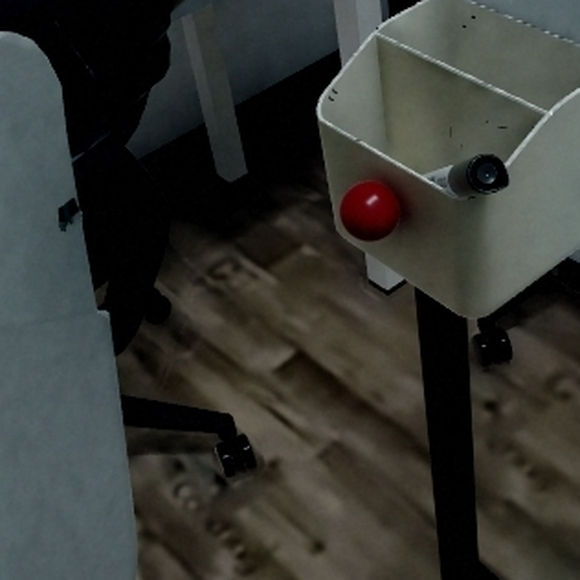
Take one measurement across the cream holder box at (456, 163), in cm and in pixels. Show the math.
Actual span: about 14.7 cm
Endpoints: (409, 282), (515, 18)
Apparent span = sqrt((515 - 409)^2 + (282 - 18)^2) = 284 px
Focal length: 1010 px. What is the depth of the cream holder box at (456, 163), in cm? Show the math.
Distance from the camera = focal length * actual span / apparent span = 1010 * 14.7 / 284 = 52.3 cm
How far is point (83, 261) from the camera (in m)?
0.21
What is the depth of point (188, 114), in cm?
216.3
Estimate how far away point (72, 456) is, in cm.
20.9
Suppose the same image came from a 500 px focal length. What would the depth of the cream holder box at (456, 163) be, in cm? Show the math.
Distance from the camera = focal length * actual span / apparent span = 500 * 14.7 / 284 = 25.9 cm
